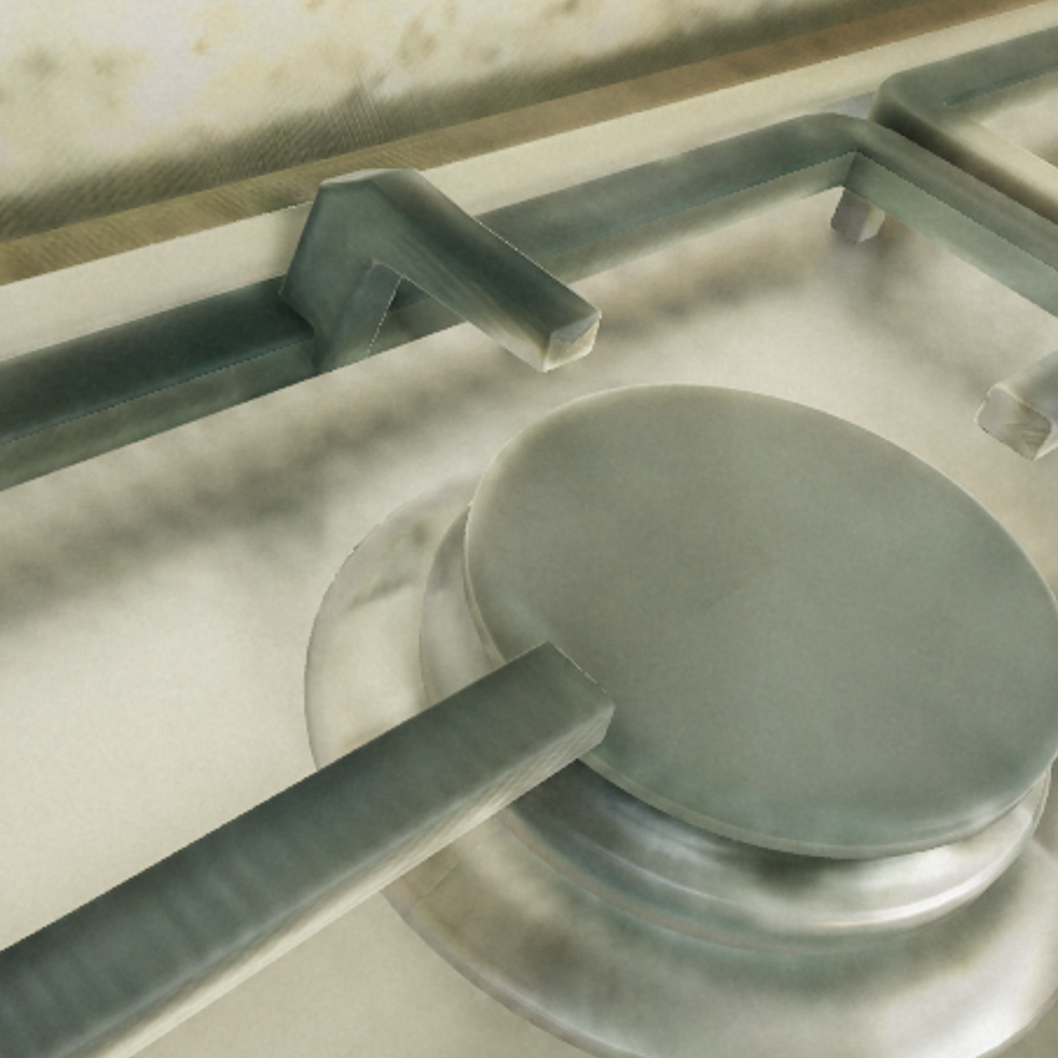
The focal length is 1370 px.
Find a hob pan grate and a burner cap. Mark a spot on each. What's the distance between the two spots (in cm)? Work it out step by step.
Hob pan grate: at (80, 392), depth ≈ 17.9 cm
Burner cap: at (736, 677), depth ≈ 15.3 cm
Difference across the image ≈ 8.8 cm
Depth difference = 17.9 - 15.3 = 2.6 cm
Total distance = √(difference across the image² + depth difference²) = √(8.8² + 2.6²) = 9.2 cm
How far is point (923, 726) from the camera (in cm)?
15.3
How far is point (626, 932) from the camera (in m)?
0.153
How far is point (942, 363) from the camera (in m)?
0.262
